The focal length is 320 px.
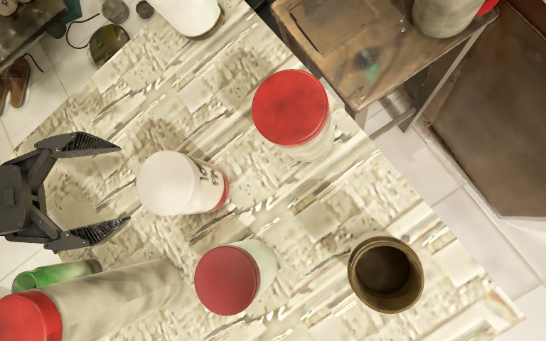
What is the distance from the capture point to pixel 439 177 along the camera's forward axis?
1.223 meters

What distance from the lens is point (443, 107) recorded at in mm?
1050

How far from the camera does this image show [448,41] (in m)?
0.555

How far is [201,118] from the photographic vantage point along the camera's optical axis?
607mm

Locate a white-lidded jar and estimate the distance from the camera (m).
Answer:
(183, 187), 0.444 m

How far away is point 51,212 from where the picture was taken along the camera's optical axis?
26.36 inches

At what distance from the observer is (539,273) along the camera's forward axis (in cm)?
111.1

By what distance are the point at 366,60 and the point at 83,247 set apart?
533 millimetres

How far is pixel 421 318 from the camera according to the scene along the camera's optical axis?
0.479 meters

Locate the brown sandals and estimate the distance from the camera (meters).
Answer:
(23, 72), 1.710 meters

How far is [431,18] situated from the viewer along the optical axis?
20.34 inches

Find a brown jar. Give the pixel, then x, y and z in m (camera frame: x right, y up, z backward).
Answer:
(374, 253), at (0.137, -0.113, -0.435)

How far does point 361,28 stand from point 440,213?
87.9 cm

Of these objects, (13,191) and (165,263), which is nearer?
(13,191)

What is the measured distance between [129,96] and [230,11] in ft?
0.868

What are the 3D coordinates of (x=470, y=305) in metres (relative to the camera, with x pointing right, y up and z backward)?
(0.287, -0.195, -0.465)

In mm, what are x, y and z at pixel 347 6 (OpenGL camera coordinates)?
(140, 310, -605)

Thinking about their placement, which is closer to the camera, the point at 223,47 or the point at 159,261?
the point at 159,261

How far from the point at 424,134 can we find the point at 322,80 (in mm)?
470

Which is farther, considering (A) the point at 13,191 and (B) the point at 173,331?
(B) the point at 173,331
